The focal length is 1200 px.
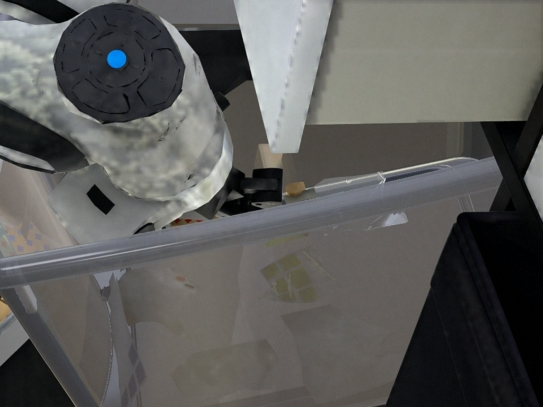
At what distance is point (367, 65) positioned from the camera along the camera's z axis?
632mm

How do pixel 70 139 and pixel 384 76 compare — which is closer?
pixel 384 76

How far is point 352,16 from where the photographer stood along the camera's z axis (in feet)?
1.98

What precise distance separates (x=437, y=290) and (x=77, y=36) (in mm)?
256

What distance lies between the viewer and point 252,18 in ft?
2.26

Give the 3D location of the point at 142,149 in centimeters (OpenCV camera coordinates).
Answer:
(-7.4, -3.1, 68.9)

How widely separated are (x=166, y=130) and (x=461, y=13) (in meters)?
0.18

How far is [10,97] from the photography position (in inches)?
27.46

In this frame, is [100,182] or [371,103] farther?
[100,182]

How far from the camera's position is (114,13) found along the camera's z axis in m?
0.67

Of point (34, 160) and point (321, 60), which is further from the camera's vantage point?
point (34, 160)

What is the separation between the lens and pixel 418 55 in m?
0.63

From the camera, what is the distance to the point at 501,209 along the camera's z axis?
0.70m

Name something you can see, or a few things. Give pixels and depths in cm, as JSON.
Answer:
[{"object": "small tan block", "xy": [289, 188], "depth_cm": 110.0}]

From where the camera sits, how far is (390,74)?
64.0 centimetres

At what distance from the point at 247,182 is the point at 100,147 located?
0.22 m

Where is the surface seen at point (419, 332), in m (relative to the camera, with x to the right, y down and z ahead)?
(0.092, 0.081, 0.751)

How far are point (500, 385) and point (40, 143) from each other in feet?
0.98
